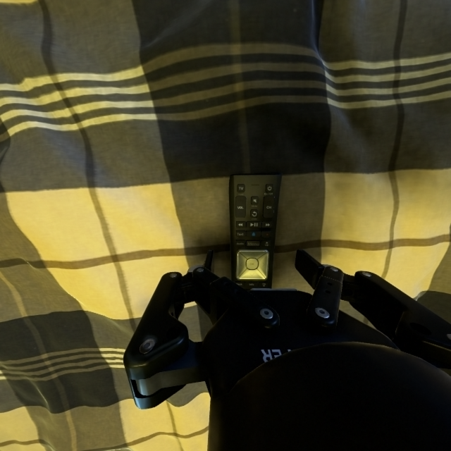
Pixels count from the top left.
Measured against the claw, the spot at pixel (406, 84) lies right.
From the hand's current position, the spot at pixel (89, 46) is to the left.
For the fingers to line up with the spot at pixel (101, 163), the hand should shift 15.7 cm left.
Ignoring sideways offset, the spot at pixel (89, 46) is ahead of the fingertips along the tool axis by 0.9 cm.
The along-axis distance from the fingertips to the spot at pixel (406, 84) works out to 0.7 cm.
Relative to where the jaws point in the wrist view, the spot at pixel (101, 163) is 9.6 cm up.
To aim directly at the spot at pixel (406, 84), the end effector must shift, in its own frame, up.
